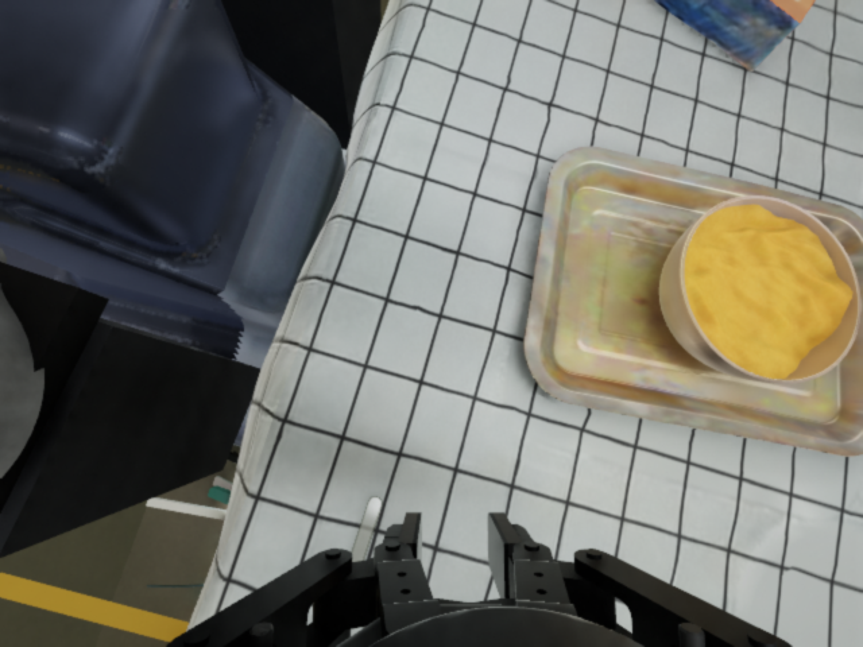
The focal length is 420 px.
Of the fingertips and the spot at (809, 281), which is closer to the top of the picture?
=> The spot at (809, 281) is nearer the top of the picture than the fingertips.
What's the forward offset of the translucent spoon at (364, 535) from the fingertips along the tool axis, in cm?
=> 8.0 cm forward.
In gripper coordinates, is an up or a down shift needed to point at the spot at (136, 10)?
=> For pointing at the spot at (136, 10), the required vertical shift in the gripper's frame is up.
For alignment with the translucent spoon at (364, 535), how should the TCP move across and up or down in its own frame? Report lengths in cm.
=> Shift 5.0 cm to the left and 2.6 cm down.
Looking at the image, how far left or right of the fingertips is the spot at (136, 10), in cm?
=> Something like 20.4 cm to the left.
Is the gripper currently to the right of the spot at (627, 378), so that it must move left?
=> no
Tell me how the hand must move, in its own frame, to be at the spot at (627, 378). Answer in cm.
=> Measured from the fingertips in gripper coordinates, the spot at (627, 378) lies 12.4 cm to the right, 6.7 cm up and 10.6 cm forward.
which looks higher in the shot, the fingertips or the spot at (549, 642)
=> The fingertips are higher in the shot.
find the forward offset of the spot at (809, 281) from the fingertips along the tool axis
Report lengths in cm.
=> Estimated 7.3 cm.
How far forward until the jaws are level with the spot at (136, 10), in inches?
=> About 2.6 in, forward only.
